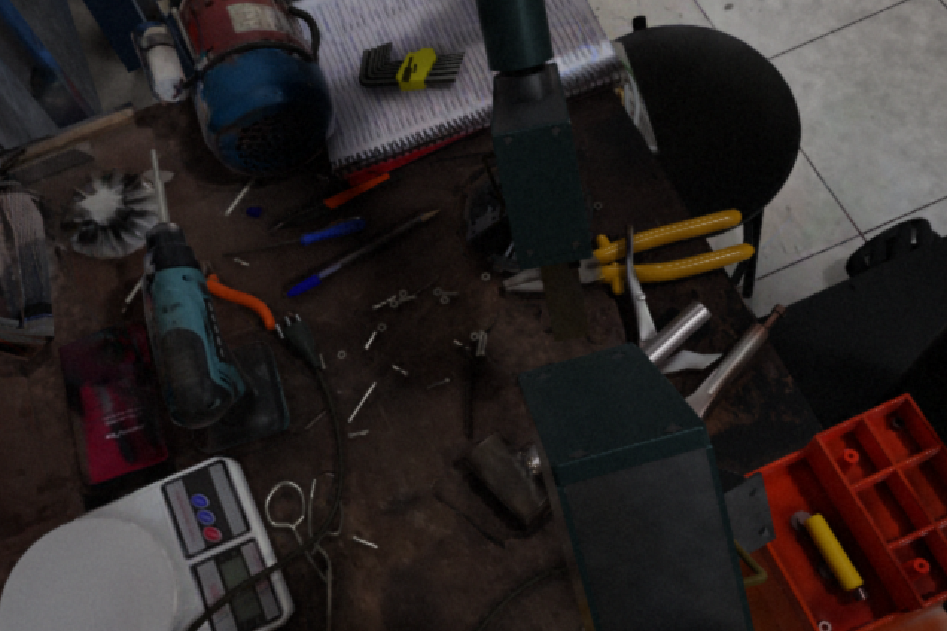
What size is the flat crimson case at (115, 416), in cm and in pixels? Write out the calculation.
Actual size ≈ 13.5 cm
Endpoints: (99, 330), (127, 477)
Size in pixels = √((127 - 99)² + (477 - 330)²) = 150 px
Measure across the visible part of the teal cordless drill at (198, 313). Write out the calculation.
Actual size ≈ 23.9 cm
Endpoints: (150, 157), (239, 443)
Size in pixels = √((239 - 150)² + (443 - 157)²) = 300 px
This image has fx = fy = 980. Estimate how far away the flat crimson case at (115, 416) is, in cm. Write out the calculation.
Depth = focal length · actual size / size in pixels = 980 · 13.5 / 150 = 88.2 cm
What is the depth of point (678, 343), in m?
0.77
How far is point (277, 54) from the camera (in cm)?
84.4
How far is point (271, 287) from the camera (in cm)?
88.0
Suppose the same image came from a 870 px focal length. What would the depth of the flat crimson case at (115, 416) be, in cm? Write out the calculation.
Depth = focal length · actual size / size in pixels = 870 · 13.5 / 150 = 78.3 cm
